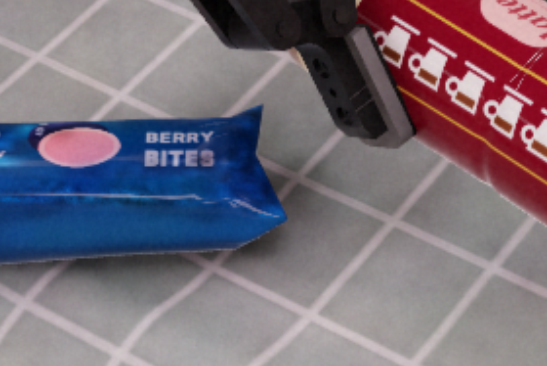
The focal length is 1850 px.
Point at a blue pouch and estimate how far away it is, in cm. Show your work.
Location: (141, 206)
Endpoints: (83, 121), (92, 258)
Apparent size = √((92 - 83)² + (258 - 121)²) = 137 px
Real size ≈ 4.5 cm
Depth = focal length × real size / apparent size = 1850 × 4.5 / 137 = 60.8 cm
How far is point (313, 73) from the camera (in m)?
0.526
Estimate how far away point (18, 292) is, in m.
0.579
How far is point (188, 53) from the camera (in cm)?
66.3
